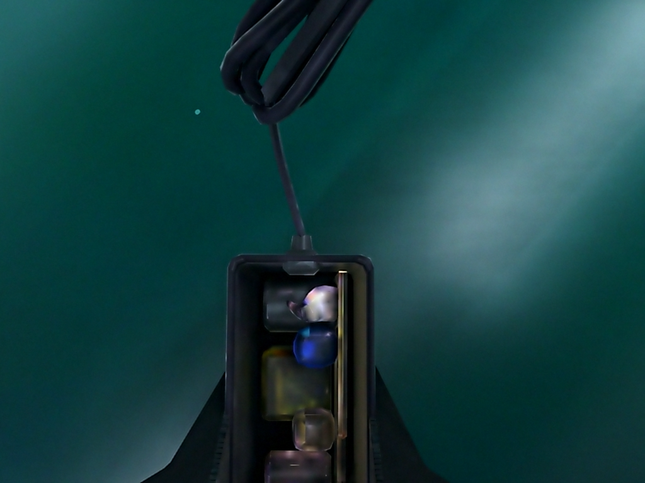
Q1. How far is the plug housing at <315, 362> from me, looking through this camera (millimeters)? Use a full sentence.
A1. Along the camera's viewing axis, the plug housing at <315, 362> is 111 mm out.

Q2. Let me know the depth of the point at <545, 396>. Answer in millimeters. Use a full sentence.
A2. The point at <545, 396> lies at roughly 164 mm from the camera.

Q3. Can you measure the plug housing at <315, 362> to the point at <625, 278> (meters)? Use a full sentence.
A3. The vector from the plug housing at <315, 362> to the point at <625, 278> has a length of 0.103 m.

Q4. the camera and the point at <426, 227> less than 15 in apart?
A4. yes

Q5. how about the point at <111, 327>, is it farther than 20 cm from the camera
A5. no

